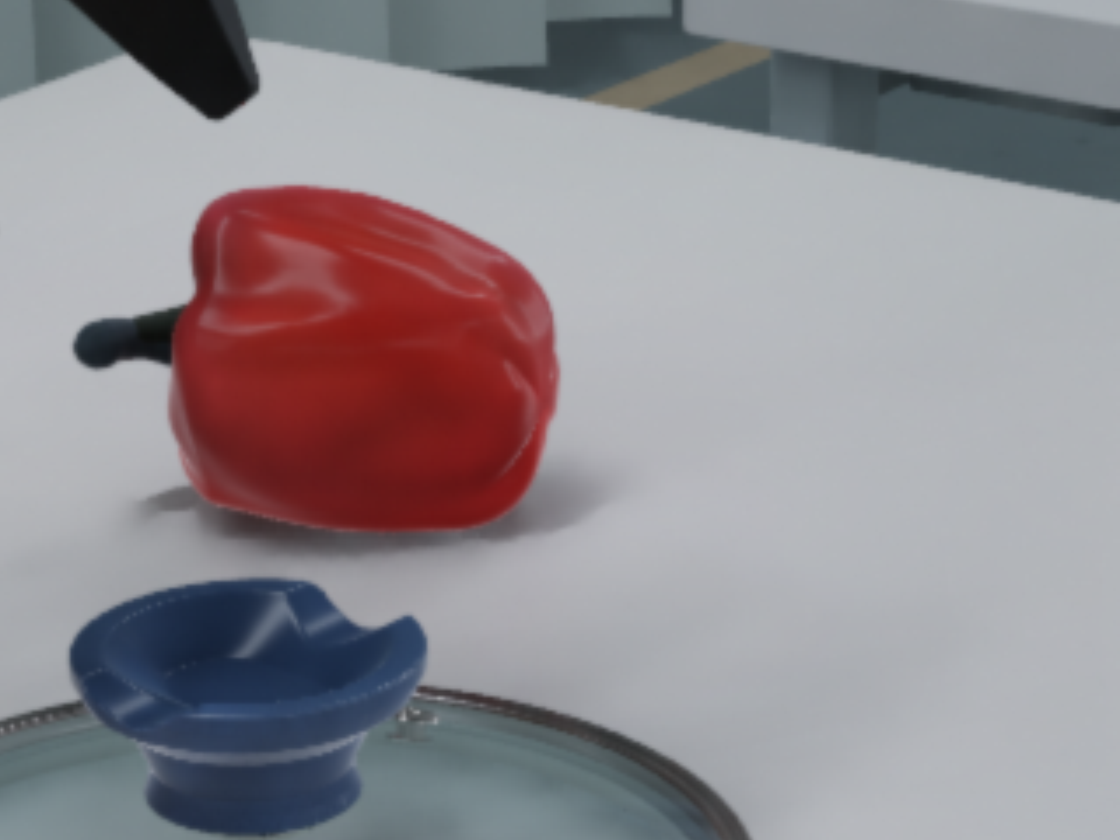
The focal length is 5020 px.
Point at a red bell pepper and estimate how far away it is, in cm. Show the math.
Pixel: (288, 348)
Endpoints: (144, 315), (555, 411)
Size in pixels = sqrt((555 - 144)^2 + (411 - 315)^2) = 422 px
Physical size ≈ 8.8 cm
Depth = focal length * physical size / size in pixels = 5020 * 8.8 / 422 = 104.7 cm
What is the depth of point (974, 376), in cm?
111.3
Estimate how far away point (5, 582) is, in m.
1.02
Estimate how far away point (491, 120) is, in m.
1.31
